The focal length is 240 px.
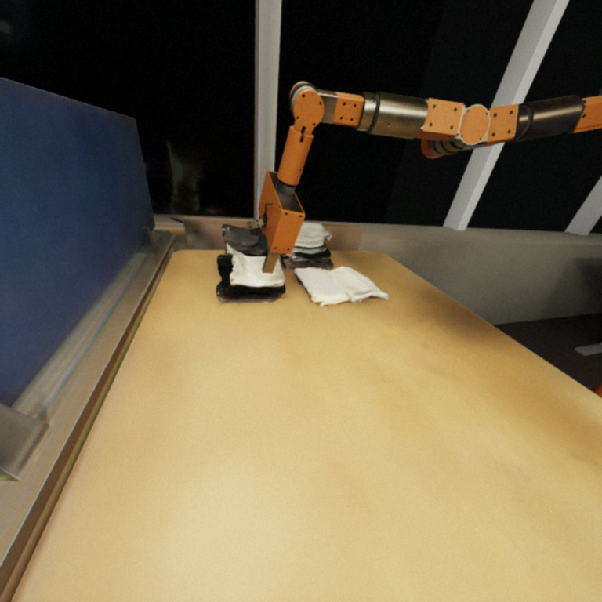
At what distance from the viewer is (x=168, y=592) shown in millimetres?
221

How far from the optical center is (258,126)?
1.155 m

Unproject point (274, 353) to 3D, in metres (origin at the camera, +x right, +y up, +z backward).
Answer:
(-0.054, -0.109, -0.496)

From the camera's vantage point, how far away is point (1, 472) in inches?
8.91

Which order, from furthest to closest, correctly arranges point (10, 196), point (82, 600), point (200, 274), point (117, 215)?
point (200, 274), point (117, 215), point (10, 196), point (82, 600)

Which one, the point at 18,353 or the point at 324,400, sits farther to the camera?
the point at 324,400

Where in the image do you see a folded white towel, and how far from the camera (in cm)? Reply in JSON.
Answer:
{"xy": [249, 266], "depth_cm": 65.7}

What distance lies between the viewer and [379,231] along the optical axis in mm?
1517

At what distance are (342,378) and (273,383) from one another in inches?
5.16

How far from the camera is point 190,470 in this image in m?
0.304

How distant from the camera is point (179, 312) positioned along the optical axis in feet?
1.909

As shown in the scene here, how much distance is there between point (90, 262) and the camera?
1.392ft

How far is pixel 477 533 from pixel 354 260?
0.857m

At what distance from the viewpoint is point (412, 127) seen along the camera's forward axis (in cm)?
41.1

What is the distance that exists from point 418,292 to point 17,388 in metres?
0.908

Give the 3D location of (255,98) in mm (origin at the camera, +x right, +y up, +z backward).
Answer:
(-217, 978, -1166)

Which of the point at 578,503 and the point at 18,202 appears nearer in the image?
the point at 18,202

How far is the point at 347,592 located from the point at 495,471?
26.0 centimetres
